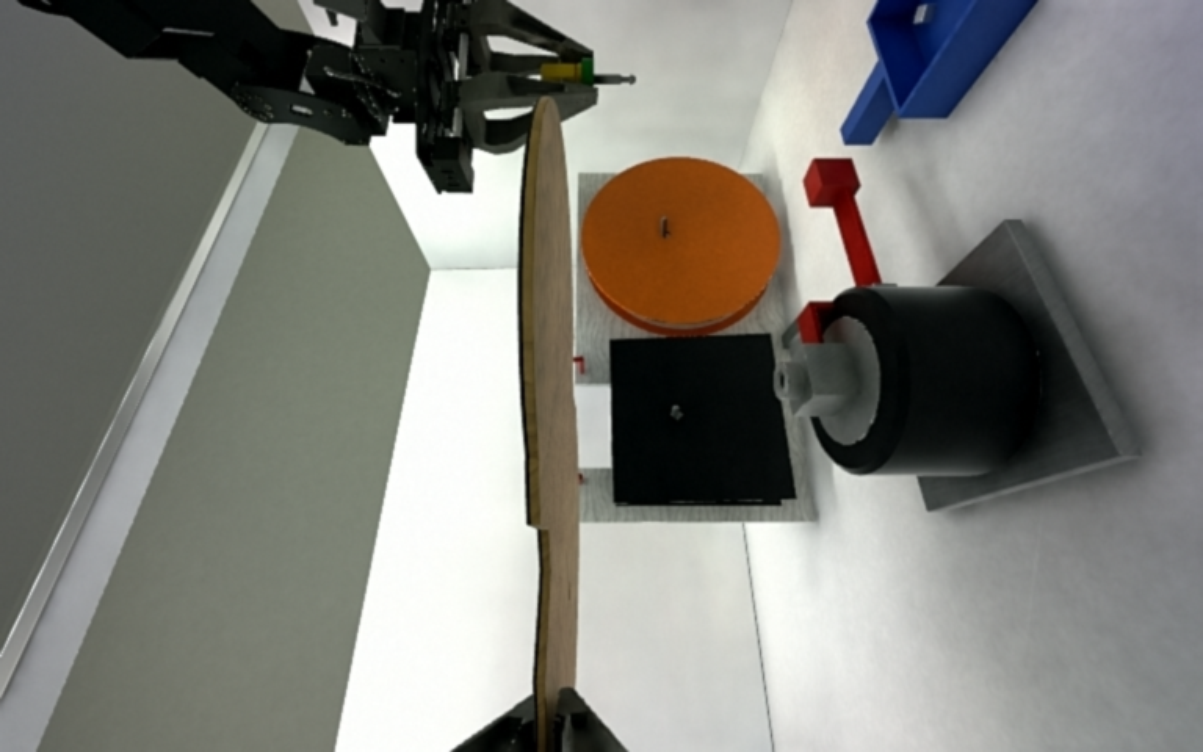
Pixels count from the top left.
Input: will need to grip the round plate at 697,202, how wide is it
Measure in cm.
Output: 18.7 centimetres.
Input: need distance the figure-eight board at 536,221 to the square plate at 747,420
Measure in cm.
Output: 32.5 centimetres.
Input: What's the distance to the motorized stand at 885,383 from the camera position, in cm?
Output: 19.2 centimetres.
